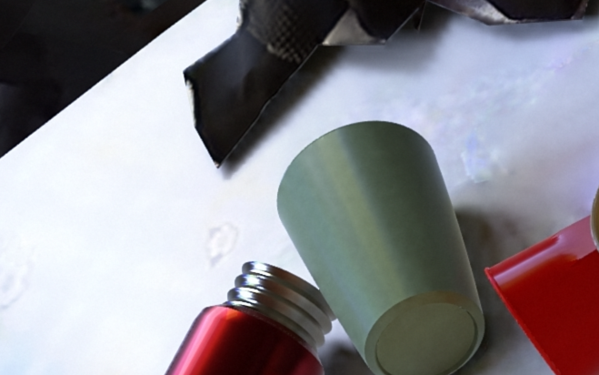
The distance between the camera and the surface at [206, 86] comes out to 166 centimeters.
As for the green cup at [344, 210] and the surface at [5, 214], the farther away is the surface at [5, 214].
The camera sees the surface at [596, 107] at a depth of 149 centimeters.
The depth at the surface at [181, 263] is 162 centimeters.
